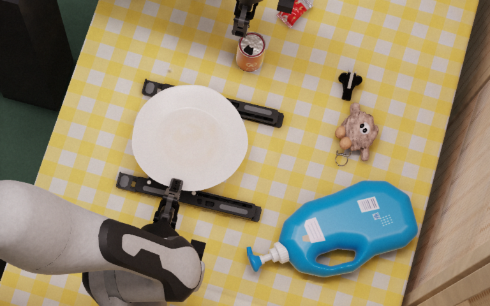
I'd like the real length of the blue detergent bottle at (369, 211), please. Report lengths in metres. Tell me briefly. It's about 0.24 meters long.
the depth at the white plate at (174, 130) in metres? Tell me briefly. Estimated at 2.05 meters.
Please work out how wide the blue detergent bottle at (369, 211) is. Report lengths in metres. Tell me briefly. Around 0.14 meters across.
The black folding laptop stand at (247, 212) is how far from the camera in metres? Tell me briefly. Estimated at 2.05 meters.
